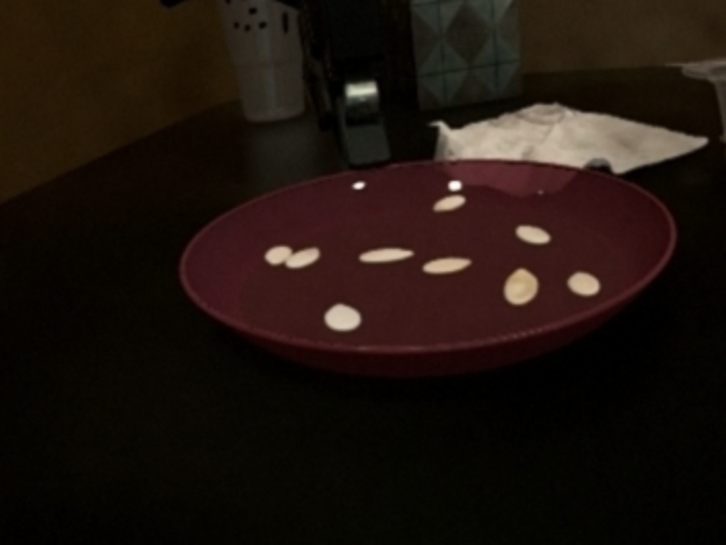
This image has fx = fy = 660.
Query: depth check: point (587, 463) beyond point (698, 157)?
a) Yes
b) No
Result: b
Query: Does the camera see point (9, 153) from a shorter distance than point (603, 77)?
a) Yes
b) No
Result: b
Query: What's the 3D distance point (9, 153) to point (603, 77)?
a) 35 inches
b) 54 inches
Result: a
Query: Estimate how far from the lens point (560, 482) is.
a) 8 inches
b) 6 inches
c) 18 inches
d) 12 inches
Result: b
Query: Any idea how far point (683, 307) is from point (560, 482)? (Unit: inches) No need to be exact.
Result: 4 inches
